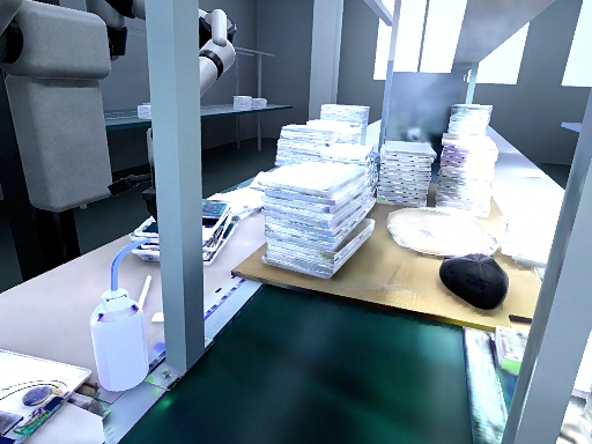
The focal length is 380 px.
[request] Ranking the pale rectangular slab @ 355,232 and the white squeeze bottle @ 108,328 by distance from the camera, which comes out farther?
[reply] the pale rectangular slab
[request] If you stretched a string from the spot at 51,264 straight to the grey metal post @ 176,190, how long would it be? Write numbers in words.
[reply] seven hundred twenty-six millimetres
[request] Depth estimate for the white-framed teal panel @ 214,213, please. Write numbers in words.
[reply] nine hundred seventeen millimetres
